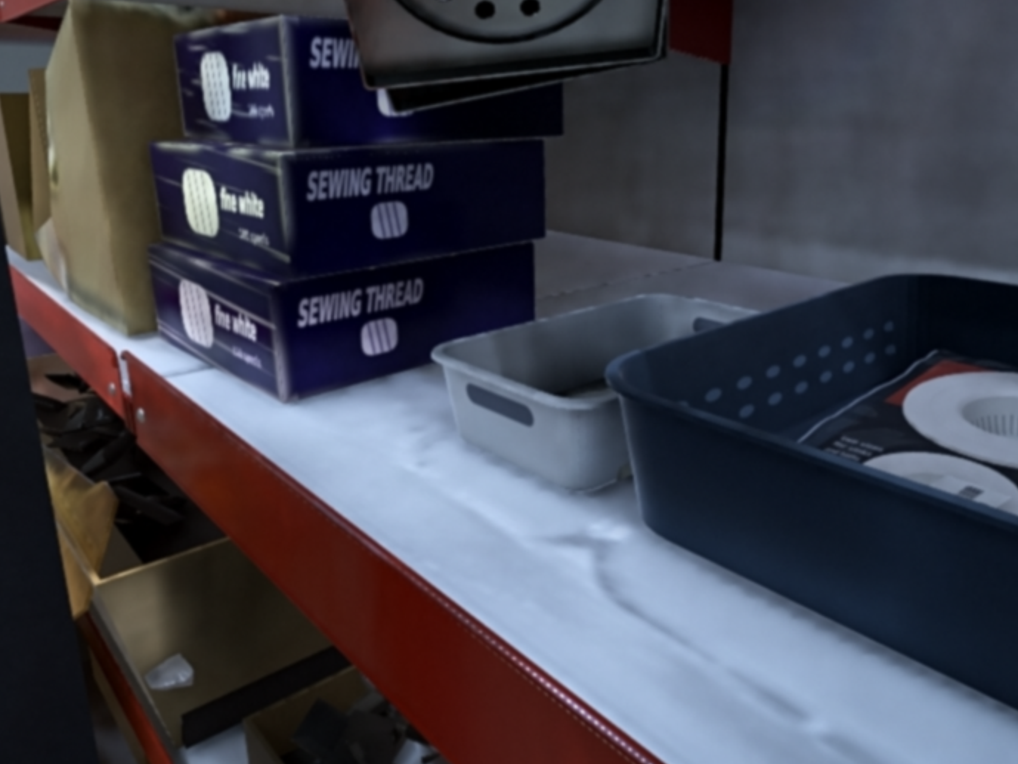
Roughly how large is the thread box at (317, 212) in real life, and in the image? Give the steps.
Real size: about 28.6 cm
Opposite edges: (158, 214), (544, 211)
Size in the image = sqrt((544 - 158)^2 + (214 - 211)^2) = 386 px
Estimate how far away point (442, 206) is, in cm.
56.7
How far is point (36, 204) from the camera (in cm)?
91.8
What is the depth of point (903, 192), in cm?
77.5
